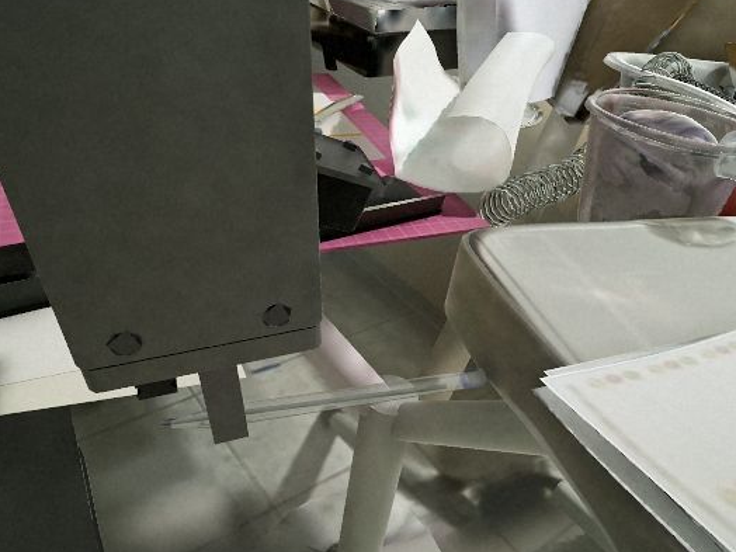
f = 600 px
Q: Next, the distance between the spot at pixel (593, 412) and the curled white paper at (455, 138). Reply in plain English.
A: I'd say 33.5 cm.
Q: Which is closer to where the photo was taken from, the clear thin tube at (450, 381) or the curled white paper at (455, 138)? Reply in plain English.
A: The clear thin tube.
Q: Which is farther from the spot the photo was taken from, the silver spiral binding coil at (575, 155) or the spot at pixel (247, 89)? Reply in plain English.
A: The silver spiral binding coil at (575, 155) is further away.
